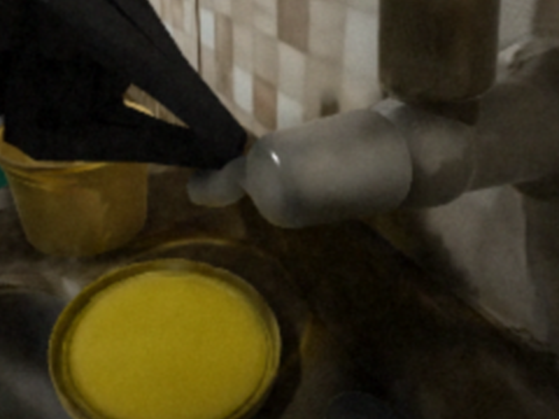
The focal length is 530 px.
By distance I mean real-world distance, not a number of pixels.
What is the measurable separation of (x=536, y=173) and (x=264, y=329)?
0.174 meters

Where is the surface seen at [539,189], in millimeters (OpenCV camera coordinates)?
(71, -9, 174)

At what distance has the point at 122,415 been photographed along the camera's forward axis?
0.820 feet

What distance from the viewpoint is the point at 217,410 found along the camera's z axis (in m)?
0.258

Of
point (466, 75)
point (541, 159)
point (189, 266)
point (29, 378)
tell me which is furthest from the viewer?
point (29, 378)

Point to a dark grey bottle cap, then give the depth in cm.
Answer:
(352, 417), 25.7 cm

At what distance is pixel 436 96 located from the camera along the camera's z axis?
13.4 centimetres

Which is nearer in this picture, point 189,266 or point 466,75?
point 466,75

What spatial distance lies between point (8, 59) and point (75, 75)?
1.51 inches

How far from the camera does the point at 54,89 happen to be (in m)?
0.168

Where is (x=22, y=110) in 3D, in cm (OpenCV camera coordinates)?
(-8.9, -3.4, 16.8)

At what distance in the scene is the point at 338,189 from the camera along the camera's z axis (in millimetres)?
129

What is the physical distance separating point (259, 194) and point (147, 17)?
0.077m

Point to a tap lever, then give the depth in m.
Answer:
(224, 194), 0.163 m

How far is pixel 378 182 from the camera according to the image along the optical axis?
13.3 centimetres

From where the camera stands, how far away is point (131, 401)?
0.841 feet

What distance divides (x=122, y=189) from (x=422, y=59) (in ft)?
0.792

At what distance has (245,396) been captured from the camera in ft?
0.865

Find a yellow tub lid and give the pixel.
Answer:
(173, 317)

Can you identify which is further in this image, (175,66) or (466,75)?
(175,66)
